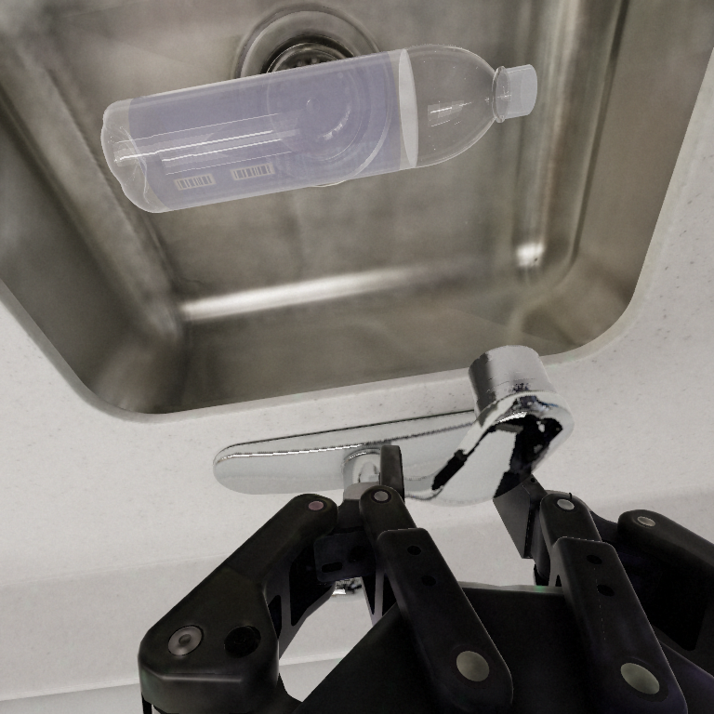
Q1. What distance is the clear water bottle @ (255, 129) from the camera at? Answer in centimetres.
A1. 26.1 centimetres

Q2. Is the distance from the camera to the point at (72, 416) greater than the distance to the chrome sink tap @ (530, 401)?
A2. yes

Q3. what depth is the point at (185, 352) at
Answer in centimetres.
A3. 39.3 centimetres

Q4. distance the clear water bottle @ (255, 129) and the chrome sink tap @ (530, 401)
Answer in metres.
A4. 0.242 metres

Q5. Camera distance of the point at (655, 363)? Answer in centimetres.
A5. 30.4 centimetres

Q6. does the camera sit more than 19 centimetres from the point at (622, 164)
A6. yes

